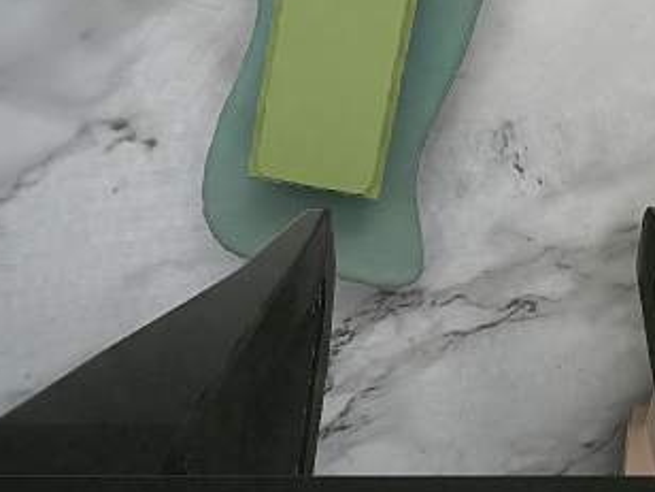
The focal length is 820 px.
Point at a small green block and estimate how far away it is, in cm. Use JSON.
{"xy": [337, 92], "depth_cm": 18.8}
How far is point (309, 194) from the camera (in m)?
0.218
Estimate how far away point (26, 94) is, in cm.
23.6
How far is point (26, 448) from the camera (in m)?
0.069
